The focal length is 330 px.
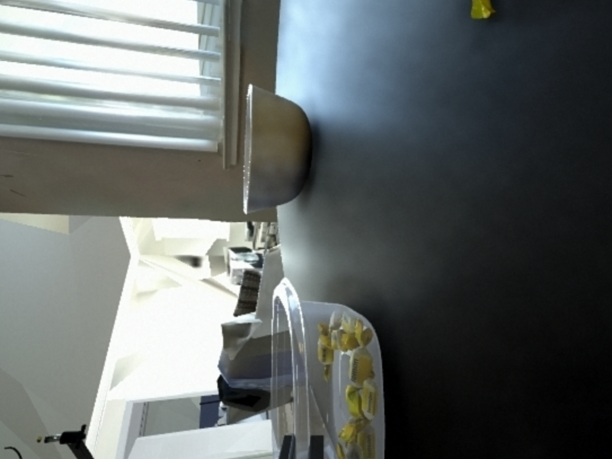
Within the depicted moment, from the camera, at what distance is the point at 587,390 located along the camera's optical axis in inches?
3.60

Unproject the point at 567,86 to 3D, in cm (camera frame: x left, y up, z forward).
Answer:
(-8.3, 4.5, 10.1)

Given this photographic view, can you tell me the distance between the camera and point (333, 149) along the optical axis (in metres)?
0.336

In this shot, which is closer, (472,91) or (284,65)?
(472,91)

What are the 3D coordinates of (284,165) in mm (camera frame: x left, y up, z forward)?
(23, 73, 378)

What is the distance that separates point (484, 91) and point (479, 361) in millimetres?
112

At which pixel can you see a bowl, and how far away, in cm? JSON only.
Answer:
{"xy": [269, 138], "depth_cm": 36.4}

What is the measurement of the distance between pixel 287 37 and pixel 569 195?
650 millimetres

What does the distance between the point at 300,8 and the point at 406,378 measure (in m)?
0.554

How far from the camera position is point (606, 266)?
0.088 meters

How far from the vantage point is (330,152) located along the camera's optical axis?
343 mm

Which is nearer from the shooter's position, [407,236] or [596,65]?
[596,65]

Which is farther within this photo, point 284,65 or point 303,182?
point 284,65

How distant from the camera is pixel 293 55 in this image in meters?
0.570

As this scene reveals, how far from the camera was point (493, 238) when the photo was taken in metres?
0.128

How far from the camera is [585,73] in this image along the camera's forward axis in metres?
0.096

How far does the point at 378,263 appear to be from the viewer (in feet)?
0.743

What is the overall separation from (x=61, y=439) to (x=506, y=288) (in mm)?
938
